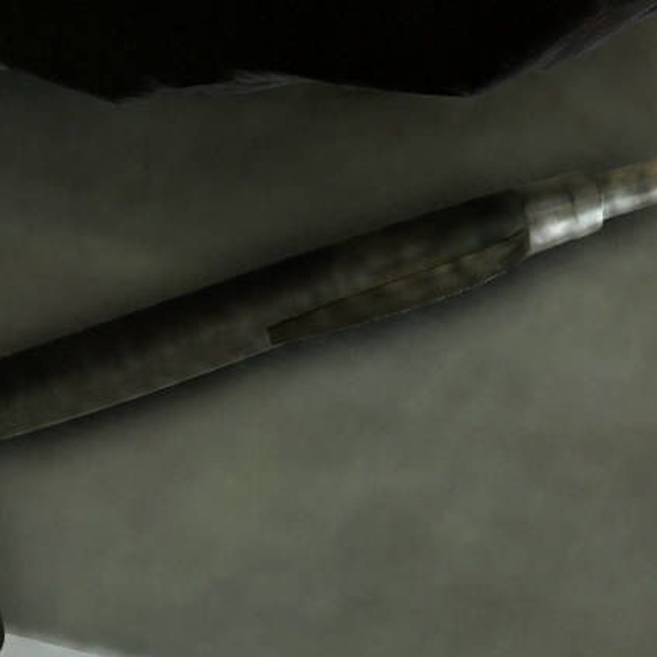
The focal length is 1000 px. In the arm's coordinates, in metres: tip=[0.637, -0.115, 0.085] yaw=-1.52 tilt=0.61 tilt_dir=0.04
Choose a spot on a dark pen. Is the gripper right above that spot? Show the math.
Dark pen: at (443, 239)
Where the gripper would land: (398, 521)
Gap right in the picture: about 0.006 m
Gap up in the picture: about 0.037 m
Picture right, in the arm's axes = (cos(yaw), sin(yaw)) = (cos(-1.52), sin(-1.52)) = (0.051, -0.999)
Picture up, in the arm's axes = (-sin(yaw), cos(yaw)) = (0.999, 0.051)
Move = gap right * picture right + gap up * picture up = 0.006 * (0.051, -0.999) + 0.037 * (0.999, 0.051) = (0.037, -0.004) m
Target = tip + move = (0.637, -0.115) + (0.037, -0.004) = (0.674, -0.119) m
Length of the move = sqrt(0.037^2 + (-0.004)^2) = 0.037 m
Lined up (within 0.02 m)? 0.037 >= 0.02, so no
